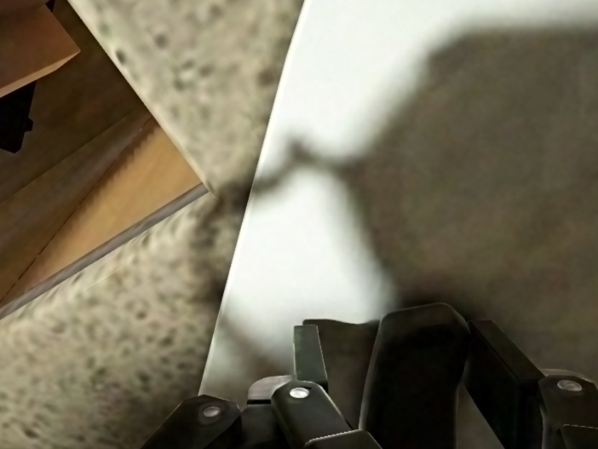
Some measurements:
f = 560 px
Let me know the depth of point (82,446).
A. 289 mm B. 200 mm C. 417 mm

B

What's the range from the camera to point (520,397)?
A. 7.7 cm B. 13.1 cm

B

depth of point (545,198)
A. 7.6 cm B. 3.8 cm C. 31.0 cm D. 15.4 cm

D

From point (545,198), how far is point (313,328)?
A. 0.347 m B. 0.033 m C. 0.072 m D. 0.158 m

C

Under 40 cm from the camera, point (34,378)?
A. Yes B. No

A

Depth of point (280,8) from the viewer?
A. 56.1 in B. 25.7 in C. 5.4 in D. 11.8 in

C

